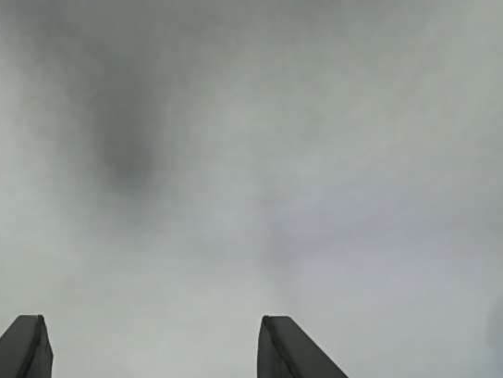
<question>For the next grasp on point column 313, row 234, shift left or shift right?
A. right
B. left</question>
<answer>A</answer>
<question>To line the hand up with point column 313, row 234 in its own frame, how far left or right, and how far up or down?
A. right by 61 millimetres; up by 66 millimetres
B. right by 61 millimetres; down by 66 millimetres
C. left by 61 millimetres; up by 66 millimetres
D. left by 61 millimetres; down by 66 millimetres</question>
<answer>B</answer>
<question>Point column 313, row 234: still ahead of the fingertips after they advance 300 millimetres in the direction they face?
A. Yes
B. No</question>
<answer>B</answer>
